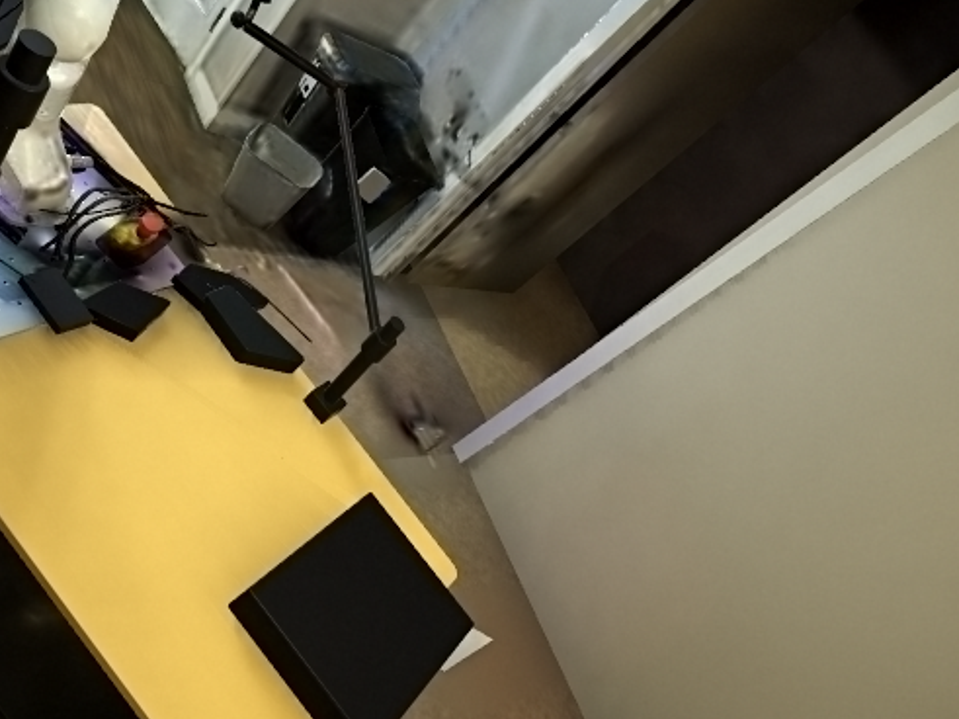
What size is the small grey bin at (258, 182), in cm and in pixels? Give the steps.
Real size ≈ 32.9 cm
Opposite edges: (232, 209), (296, 144)
Apparent size = √((296 − 232)² + (209 − 144)²) = 91 px
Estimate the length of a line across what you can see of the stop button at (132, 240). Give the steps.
Real size ≈ 11.8 cm
Opposite edges: (109, 259), (161, 218)
Apparent size = √((161 − 109)² + (259 − 218)²) = 66 px
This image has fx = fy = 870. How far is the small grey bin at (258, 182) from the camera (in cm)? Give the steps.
Depth = focal length × real size ÷ apparent size = 870 × 32.9 ÷ 91 = 314.5 cm
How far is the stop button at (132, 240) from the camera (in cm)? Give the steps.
Depth = focal length × real size ÷ apparent size = 870 × 11.8 ÷ 66 = 155.5 cm
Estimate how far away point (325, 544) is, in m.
1.417
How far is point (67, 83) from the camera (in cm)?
133.8
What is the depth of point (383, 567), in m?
1.470
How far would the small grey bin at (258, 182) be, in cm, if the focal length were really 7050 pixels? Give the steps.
Depth = focal length × real size ÷ apparent size = 7050 × 32.9 ÷ 91 = 2548.8 cm
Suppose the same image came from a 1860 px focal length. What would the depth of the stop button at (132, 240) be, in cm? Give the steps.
Depth = focal length × real size ÷ apparent size = 1860 × 11.8 ÷ 66 = 332.5 cm
